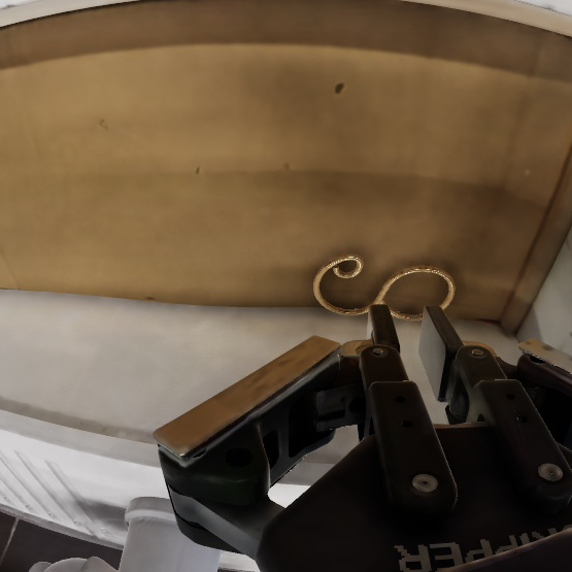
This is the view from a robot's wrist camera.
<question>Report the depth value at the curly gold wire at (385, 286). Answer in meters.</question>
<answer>Depth: 0.203 meters.</answer>
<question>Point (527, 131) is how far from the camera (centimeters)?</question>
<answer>Estimated at 14.0 centimeters.</answer>
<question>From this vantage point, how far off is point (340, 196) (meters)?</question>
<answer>The depth is 0.178 meters.</answer>
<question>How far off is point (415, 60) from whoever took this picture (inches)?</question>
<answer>Somewhere near 5.1 inches.</answer>
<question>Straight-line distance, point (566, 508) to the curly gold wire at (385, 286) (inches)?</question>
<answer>Approximately 5.8 inches.</answer>
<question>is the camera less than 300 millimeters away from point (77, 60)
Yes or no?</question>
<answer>Yes.</answer>
